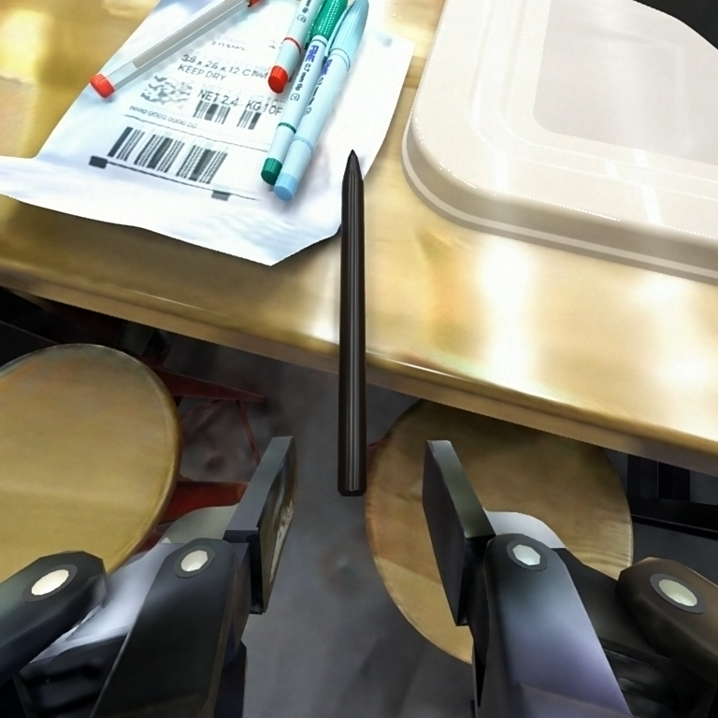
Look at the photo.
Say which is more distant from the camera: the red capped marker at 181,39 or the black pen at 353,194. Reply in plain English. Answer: The red capped marker is further.
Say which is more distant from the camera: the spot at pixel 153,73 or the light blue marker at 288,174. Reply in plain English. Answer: The spot at pixel 153,73 is further.
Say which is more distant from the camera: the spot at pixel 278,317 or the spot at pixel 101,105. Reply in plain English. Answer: The spot at pixel 101,105 is further.
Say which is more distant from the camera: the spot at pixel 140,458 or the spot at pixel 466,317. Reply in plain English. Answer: The spot at pixel 140,458 is further.
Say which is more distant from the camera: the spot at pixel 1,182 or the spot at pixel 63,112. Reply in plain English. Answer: The spot at pixel 63,112 is further.
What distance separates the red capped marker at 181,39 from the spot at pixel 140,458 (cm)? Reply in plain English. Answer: Looks like 43 centimetres.
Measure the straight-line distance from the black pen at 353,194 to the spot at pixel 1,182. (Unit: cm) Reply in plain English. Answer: About 12 centimetres.
